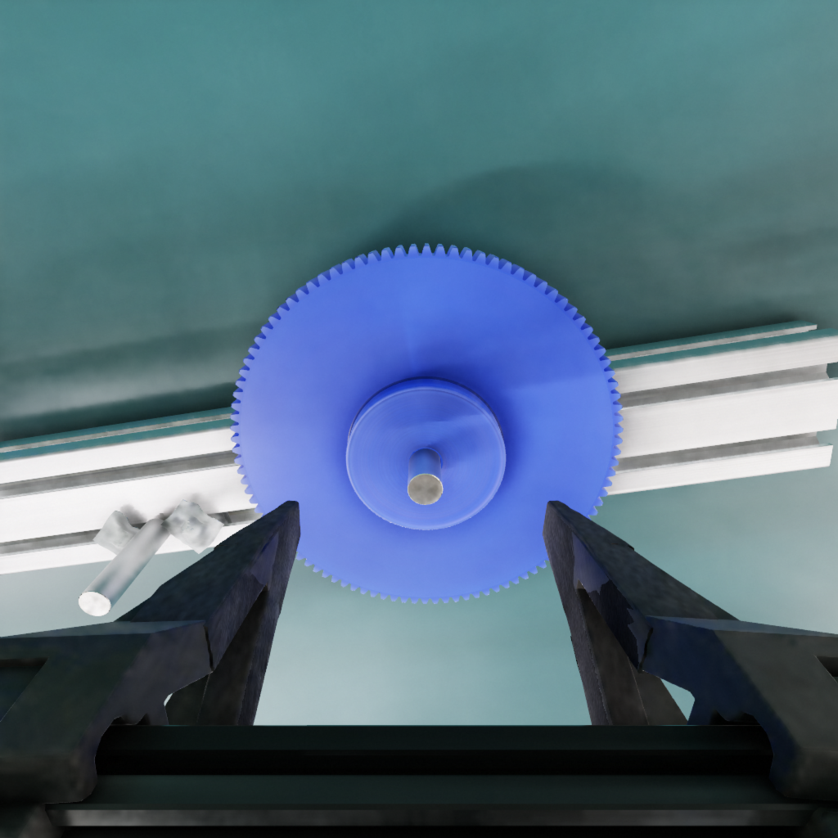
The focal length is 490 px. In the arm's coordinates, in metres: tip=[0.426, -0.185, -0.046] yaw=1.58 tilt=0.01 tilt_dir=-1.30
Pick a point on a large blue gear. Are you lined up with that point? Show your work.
Large blue gear: at (538, 426)
Where the gripper would land: (422, 495)
Offset right in the picture: about 0.044 m
Offset up in the picture: about 0.013 m
Picture right, in the arm's axes = (cos(yaw), sin(yaw)) = (cos(1.58), sin(1.58)) = (-0.009, 1.000)
Picture up, in the arm's axes = (-sin(yaw), cos(yaw)) = (-1.000, -0.009)
Move = offset right * picture right + offset up * picture up = 0.044 * (-0.009, 1.000) + 0.013 * (-1.000, -0.009) = (-0.013, 0.044) m
Target = tip + move = (0.426, -0.185) + (-0.013, 0.044) = (0.413, -0.141) m
Length of the move = sqrt((-0.013)^2 + 0.044^2) = 0.046 m
Lined up (within 0.02 m)? 0.046 >= 0.02, so no
